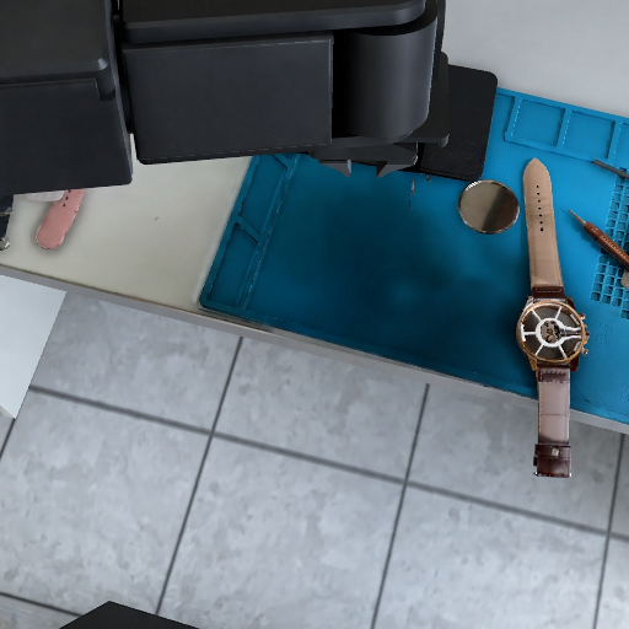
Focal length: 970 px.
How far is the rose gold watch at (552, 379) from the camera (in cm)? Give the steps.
Real size ≈ 20.5 cm
Endpoints: (552, 211), (552, 477)
Apparent size = 477 - 211 = 266 px
Distance from the camera = focal length * real size / apparent size = 970 * 20.5 / 266 = 74.8 cm
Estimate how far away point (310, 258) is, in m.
0.741
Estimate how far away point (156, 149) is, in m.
0.484
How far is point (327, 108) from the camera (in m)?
0.484
